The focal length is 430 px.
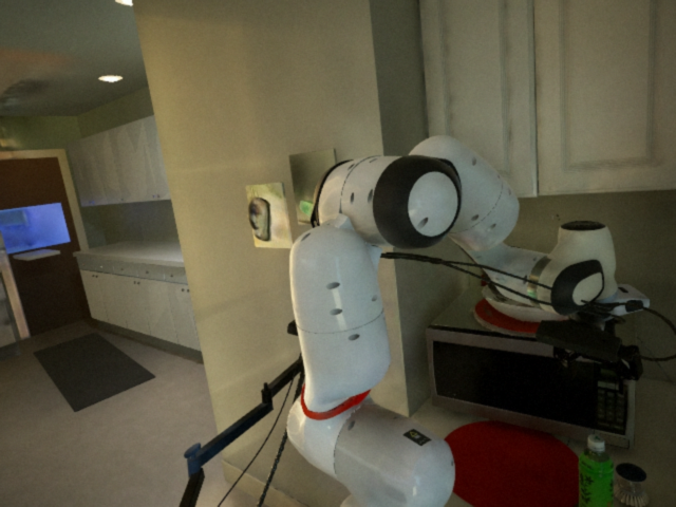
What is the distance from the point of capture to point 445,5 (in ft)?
4.200

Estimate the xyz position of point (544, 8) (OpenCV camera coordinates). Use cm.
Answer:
(54.4, -64.4, 112.7)

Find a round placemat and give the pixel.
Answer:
(507, 333)

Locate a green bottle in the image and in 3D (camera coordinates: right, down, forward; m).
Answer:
(595,480), at (0.541, 0.477, 0.901)

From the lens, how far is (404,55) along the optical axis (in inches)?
51.51

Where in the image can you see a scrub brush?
(632, 477)

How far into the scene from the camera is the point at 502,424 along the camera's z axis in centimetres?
131.6

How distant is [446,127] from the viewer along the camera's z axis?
1.366 meters

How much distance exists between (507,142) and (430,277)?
0.506 m

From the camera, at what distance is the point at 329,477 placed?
5.747 ft

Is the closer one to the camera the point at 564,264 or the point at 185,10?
the point at 564,264

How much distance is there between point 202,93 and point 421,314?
118.8cm

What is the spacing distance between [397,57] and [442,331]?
84.1cm

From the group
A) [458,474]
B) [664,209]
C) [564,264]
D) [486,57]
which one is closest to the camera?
[564,264]

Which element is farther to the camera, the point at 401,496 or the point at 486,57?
the point at 486,57

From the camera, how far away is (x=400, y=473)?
18.78 inches

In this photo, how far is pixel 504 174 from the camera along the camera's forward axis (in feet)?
4.249

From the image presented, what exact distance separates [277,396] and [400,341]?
74.4cm

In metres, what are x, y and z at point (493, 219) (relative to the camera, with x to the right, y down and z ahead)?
(0.206, -0.045, 0.566)

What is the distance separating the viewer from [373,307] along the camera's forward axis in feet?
1.609
